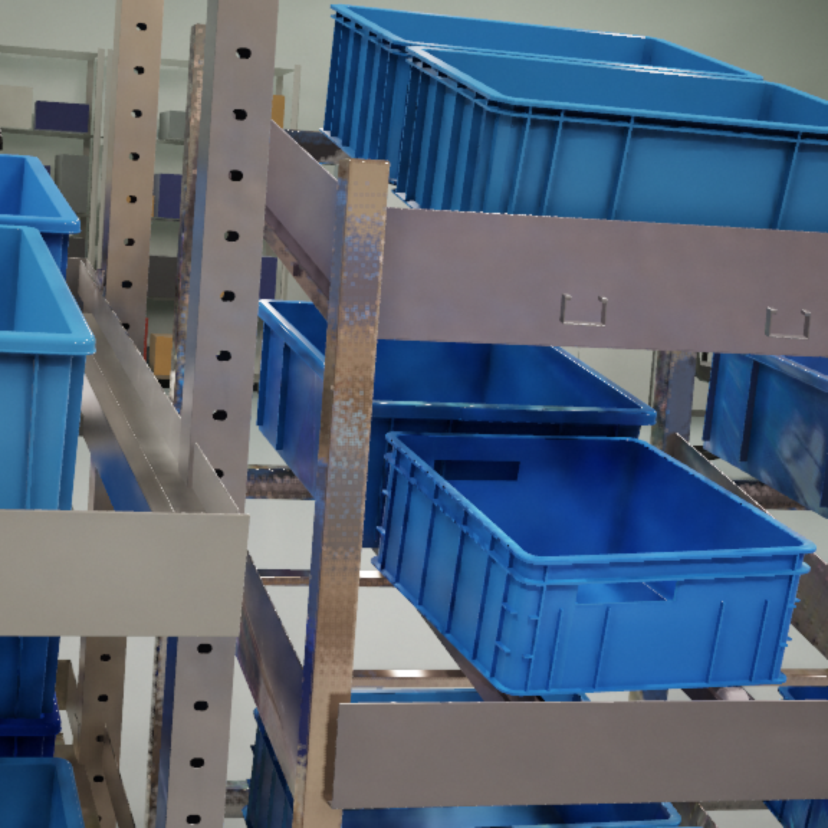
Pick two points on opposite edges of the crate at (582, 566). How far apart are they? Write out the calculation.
Real size ≈ 45.2 cm
Edges: (371, 561), (807, 572)
Apparent size = √((807 - 371)² + (572 - 561)²) = 436 px
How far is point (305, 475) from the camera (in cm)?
217.8
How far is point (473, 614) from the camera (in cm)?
171.6
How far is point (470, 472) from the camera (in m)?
1.996
